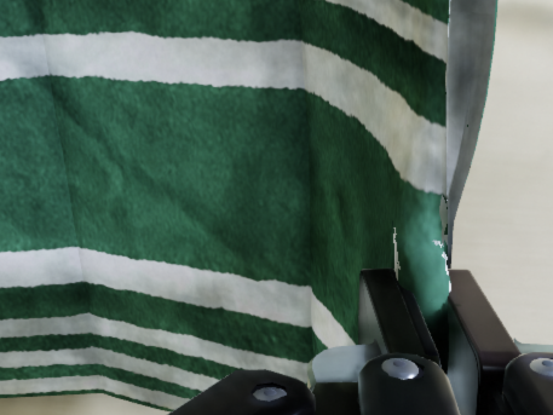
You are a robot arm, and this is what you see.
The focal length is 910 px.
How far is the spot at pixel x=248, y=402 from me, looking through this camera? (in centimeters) Its depth is about 11.5 centimeters.
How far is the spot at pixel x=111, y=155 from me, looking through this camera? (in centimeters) Its depth is about 26.6 centimeters.
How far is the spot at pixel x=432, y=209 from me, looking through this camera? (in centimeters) Its depth is about 16.2 centimeters.
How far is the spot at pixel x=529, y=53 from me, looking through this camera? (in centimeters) Its depth is about 28.1 centimeters.
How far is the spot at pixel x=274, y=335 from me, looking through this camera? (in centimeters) Its depth is about 26.0 centimeters.
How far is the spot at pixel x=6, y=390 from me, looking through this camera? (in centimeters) Its depth is about 30.3 centimeters.
